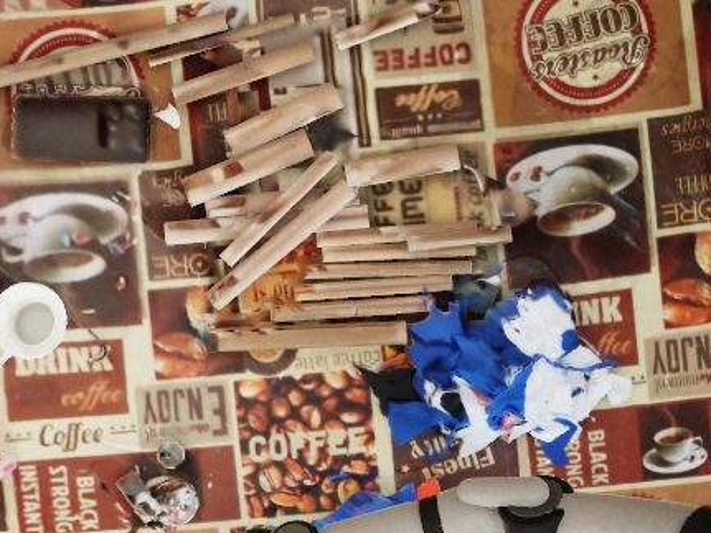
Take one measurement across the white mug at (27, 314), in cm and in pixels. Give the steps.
Physical size ≈ 9.1 cm
Endpoints: (26, 282), (29, 357)
Apparent size = √((29 - 26)² + (357 - 282)²) = 75 px
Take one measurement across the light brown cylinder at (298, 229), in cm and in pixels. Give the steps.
Physical size ≈ 22.4 cm
Endpoints: (211, 302), (351, 186)
Apparent size = √((351 - 211)² + (302 - 186)²) = 182 px
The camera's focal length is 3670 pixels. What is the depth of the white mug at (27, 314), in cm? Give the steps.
Depth = focal length × physical size / apparent size = 3670 × 9.1 / 75 = 445.3 cm
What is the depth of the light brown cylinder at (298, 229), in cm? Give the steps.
Depth = focal length × physical size / apparent size = 3670 × 22.4 / 182 = 451.7 cm
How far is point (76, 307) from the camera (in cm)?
453.6
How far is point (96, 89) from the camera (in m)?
4.547
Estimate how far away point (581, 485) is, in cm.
448.9
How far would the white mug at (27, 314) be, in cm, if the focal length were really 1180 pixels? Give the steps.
Depth = focal length × physical size / apparent size = 1180 × 9.1 / 75 = 143.2 cm
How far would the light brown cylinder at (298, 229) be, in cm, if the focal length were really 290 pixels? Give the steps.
Depth = focal length × physical size / apparent size = 290 × 22.4 / 182 = 35.7 cm
